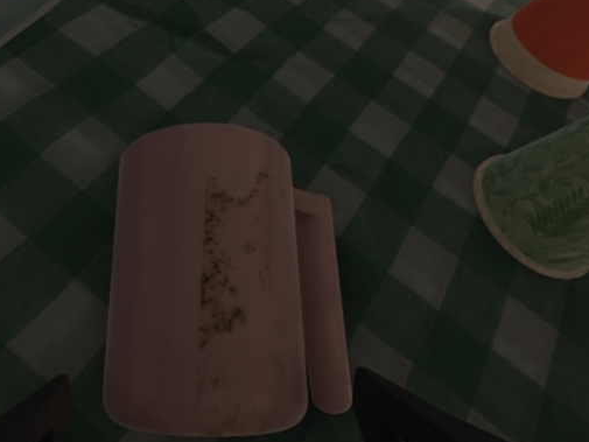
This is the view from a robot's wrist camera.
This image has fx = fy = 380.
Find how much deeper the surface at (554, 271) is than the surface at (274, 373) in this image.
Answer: Approximately 6.5 in
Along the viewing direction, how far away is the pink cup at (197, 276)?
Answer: Approximately 4.5 in
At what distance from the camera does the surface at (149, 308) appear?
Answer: Approximately 4.4 in
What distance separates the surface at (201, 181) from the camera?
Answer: Approximately 4.9 in
